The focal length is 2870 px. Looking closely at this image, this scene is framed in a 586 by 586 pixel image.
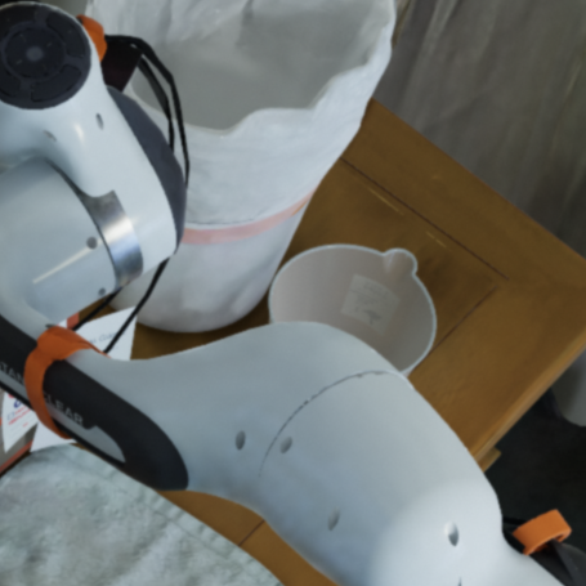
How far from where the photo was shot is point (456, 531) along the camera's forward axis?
1.498m

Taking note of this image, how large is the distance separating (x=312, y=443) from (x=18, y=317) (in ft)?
0.719

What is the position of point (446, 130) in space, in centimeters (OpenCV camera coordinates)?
(17.7, -18.7, 330.7)

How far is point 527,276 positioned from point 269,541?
14.19 inches

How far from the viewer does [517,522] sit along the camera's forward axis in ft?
5.166

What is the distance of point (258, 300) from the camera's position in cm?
238.1

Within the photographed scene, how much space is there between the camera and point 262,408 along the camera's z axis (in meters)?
1.548

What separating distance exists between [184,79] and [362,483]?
86.0cm

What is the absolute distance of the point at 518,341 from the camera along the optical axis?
242.8cm

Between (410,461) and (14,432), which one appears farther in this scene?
(14,432)

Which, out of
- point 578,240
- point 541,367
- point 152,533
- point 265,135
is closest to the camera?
point 265,135

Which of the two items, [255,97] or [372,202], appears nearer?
[255,97]

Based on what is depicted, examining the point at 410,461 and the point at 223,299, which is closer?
the point at 410,461

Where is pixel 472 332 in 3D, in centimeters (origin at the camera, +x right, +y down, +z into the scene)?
(15.1, 3.4, 242.4)

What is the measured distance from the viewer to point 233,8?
224.2 centimetres

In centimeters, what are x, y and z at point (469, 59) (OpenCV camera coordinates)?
(19.7, -26.0, 320.3)

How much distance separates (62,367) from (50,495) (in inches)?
25.82

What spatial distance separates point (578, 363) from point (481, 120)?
0.982ft

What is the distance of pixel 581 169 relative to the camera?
3.156 meters

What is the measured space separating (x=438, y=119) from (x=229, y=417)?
5.829 ft

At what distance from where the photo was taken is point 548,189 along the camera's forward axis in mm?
3260

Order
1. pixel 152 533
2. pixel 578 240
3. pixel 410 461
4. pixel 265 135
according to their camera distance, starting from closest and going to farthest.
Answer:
1. pixel 410 461
2. pixel 265 135
3. pixel 152 533
4. pixel 578 240

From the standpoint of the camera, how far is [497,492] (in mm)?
3369
